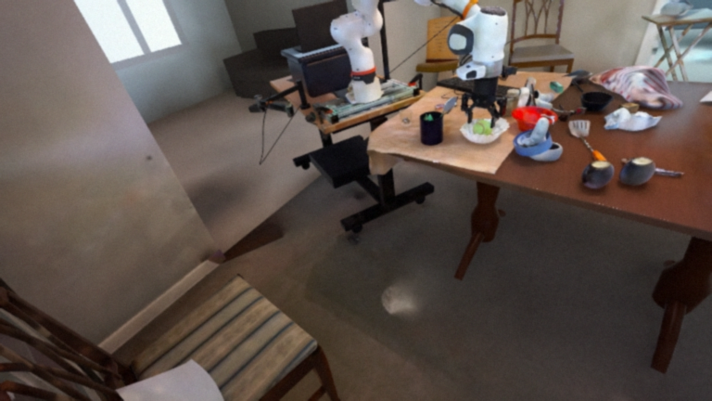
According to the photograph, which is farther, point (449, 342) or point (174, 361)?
point (449, 342)

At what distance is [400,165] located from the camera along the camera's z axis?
2572mm

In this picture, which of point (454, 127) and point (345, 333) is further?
point (345, 333)

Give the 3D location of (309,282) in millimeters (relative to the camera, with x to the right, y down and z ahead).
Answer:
(-258, 453, 1722)

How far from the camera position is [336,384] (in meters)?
1.26

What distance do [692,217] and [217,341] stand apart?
4.198 ft

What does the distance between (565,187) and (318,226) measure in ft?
5.00

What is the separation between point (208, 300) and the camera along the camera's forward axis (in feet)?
3.74

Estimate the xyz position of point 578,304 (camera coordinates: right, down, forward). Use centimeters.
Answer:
(97.7, 45.9, 137.3)

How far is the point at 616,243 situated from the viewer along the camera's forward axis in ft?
5.26

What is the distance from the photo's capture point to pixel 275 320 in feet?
3.35

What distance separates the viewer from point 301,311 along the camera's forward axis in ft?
5.17

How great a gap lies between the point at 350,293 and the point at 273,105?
986mm

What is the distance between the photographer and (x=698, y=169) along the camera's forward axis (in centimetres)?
80.2

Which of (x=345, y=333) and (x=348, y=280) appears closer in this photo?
(x=345, y=333)

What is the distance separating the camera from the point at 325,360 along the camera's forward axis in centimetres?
98.8

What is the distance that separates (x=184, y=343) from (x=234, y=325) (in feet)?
0.53
